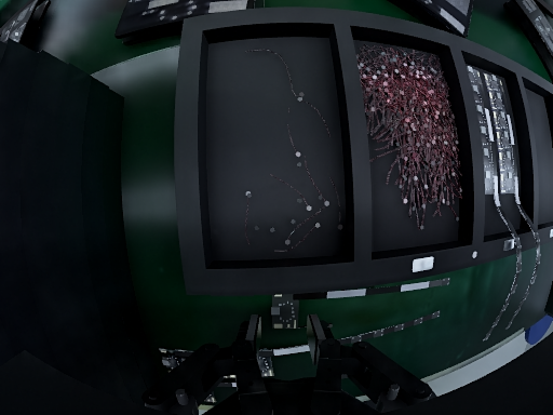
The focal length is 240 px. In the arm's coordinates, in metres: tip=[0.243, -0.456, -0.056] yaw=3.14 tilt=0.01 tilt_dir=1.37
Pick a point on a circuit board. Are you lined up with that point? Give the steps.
Circuit board: pixel (286, 309)
Where the gripper would land: (283, 313)
Gap right in the image ~ 0.003 m
Gap up in the image ~ 0.004 m
Image right, in the arm's axes = (cos(yaw), sin(yaw)) = (cos(3.14), sin(3.14)) = (-1.000, 0.002)
Image up, in the arm's axes = (-sin(yaw), cos(yaw)) = (-0.002, -1.000)
Move = gap right * image right + gap up * image up = 0.003 * (-1.000, 0.002) + 0.004 * (-0.002, -1.000) = (-0.003, -0.004) m
Target = tip + move = (0.243, -0.456) + (-0.003, -0.004) = (0.240, -0.460) m
Distance to move = sqrt((-0.003)**2 + (-0.004)**2) = 0.005 m
Lined up (within 0.02 m)? 0.005 < 0.02, so yes
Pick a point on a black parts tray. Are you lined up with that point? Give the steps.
Black parts tray: pixel (305, 158)
Where the gripper would land: (283, 313)
Gap right in the image ~ 0.016 m
Gap up in the image ~ 0.126 m
Image right, in the arm's axes = (cos(yaw), sin(yaw)) = (cos(3.14), sin(3.14)) = (-1.000, 0.002)
Image up, in the arm's axes = (-sin(yaw), cos(yaw)) = (-0.002, -1.000)
Move = gap right * image right + gap up * image up = 0.016 * (-1.000, 0.002) + 0.126 * (-0.002, -1.000) = (-0.016, -0.126) m
Target = tip + move = (0.243, -0.456) + (-0.016, -0.126) = (0.227, -0.582) m
Distance to move = sqrt((-0.016)**2 + (-0.126)**2) = 0.127 m
Lined up (within 0.02 m)? 0.127 >= 0.02, so no
